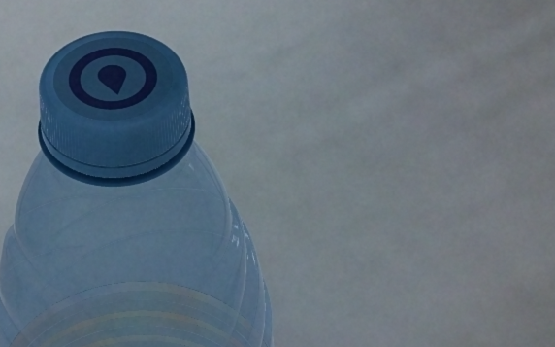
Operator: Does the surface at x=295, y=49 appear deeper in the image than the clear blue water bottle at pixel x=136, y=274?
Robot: yes
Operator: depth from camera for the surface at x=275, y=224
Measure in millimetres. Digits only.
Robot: 713
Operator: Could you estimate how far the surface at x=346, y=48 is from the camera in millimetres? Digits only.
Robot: 762
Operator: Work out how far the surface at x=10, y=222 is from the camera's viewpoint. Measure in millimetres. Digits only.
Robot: 714
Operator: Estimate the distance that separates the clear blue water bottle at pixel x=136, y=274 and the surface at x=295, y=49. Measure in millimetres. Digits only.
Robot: 241
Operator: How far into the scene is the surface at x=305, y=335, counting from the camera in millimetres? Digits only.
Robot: 684
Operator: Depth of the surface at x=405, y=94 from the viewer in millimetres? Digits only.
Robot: 748
